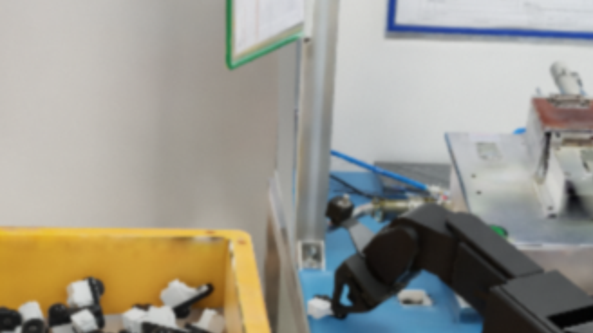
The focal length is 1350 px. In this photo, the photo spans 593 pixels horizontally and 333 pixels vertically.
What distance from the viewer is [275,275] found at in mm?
2397

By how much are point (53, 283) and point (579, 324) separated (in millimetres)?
552

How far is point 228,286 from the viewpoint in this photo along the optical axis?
4.454ft

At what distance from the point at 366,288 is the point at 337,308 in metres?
0.09

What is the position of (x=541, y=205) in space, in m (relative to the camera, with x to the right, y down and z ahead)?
(0.332, 0.052, 1.808)

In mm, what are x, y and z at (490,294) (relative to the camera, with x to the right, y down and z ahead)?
(208, 137, 1430)

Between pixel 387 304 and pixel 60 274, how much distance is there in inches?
21.68

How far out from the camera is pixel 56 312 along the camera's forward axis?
1.33 metres

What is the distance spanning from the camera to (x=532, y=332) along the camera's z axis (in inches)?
54.11

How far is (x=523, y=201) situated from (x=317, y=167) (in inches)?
11.54

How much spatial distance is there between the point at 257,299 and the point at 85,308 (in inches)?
8.21

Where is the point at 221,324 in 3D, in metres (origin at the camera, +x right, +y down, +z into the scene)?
(-0.073, 0.154, 1.312)

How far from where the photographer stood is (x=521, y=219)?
1.77m

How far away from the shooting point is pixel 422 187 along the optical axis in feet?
7.28

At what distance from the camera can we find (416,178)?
2.29 m

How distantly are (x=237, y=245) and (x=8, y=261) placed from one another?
231mm

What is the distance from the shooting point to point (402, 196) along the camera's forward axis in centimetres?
225.1

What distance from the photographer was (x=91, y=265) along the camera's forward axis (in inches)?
54.52
